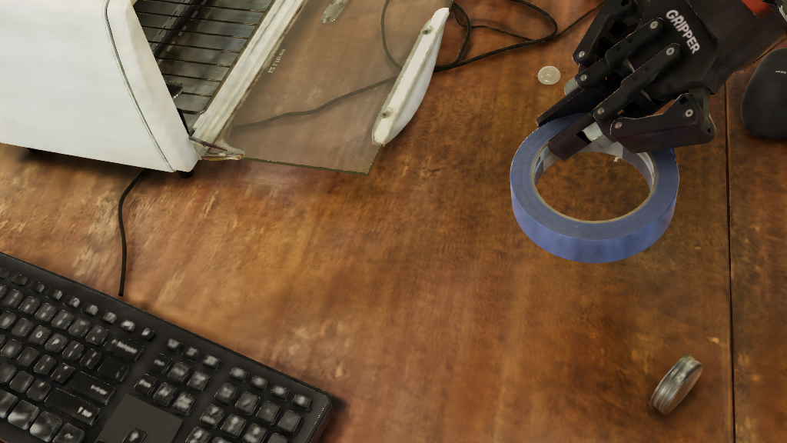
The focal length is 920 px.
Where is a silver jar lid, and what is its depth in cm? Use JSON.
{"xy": [684, 375], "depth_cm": 61.8}
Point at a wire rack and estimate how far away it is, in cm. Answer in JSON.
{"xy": [211, 97], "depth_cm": 82.9}
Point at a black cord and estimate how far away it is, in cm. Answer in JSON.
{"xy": [556, 26], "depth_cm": 92.5}
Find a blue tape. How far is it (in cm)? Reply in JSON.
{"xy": [551, 227], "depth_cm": 58.7}
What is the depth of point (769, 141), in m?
0.797
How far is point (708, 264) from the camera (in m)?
0.725
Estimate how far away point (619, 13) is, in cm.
62.4
